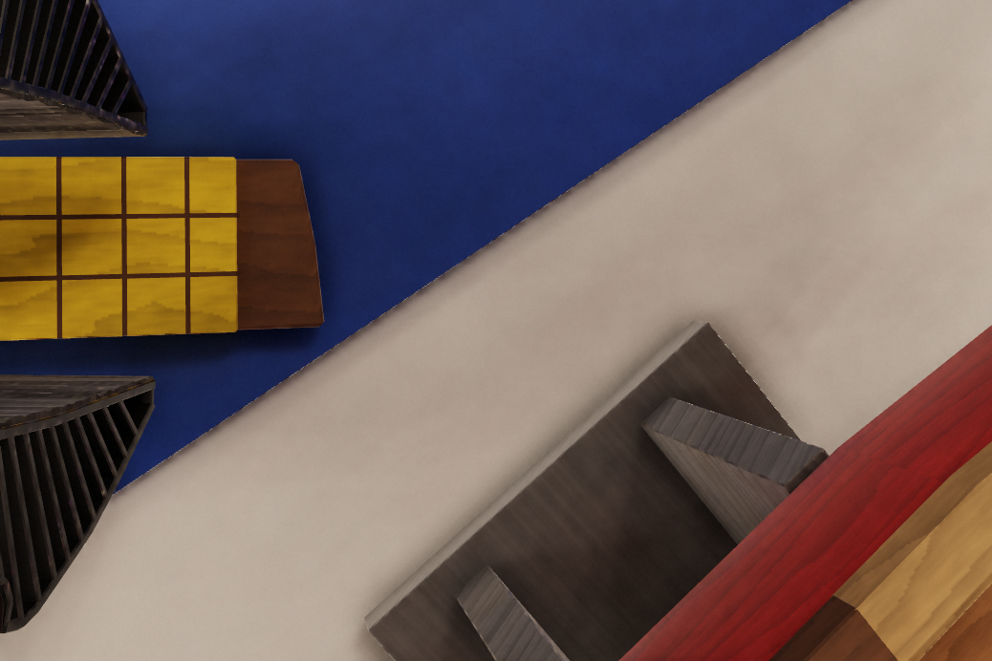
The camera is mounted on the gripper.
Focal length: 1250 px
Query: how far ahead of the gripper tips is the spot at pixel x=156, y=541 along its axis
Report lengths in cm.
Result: Approx. 3.1 centimetres.
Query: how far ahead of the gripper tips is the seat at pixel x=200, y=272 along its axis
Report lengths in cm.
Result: Approx. 2.0 centimetres.
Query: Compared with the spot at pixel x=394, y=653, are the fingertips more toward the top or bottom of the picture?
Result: The fingertips are closer to the top edge than the spot at pixel x=394, y=653.
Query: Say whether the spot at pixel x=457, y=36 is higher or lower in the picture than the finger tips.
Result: In the picture, the spot at pixel x=457, y=36 appears higher than the finger tips.
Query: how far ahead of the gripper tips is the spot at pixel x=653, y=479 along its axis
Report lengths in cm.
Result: Approx. 5.3 centimetres.
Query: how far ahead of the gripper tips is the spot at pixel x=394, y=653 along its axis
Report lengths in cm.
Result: Approx. 3.6 centimetres.
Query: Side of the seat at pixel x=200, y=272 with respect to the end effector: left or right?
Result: I'm going with right.
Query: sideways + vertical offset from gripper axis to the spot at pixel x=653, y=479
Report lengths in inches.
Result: The gripper should go 3.5 inches right and 1.7 inches down.
